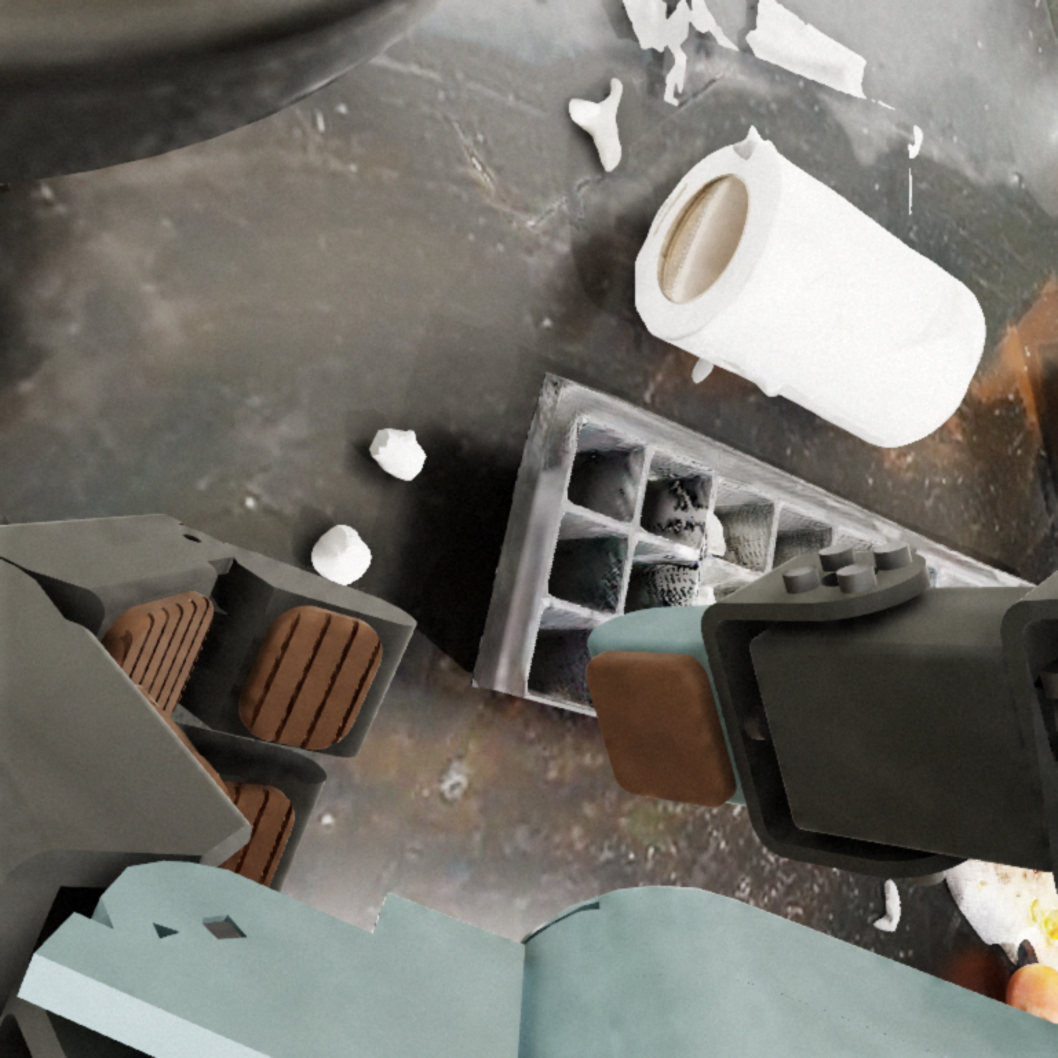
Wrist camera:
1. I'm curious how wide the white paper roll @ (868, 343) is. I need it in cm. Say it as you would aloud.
six centimetres
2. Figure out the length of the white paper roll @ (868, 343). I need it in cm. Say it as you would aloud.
twelve centimetres
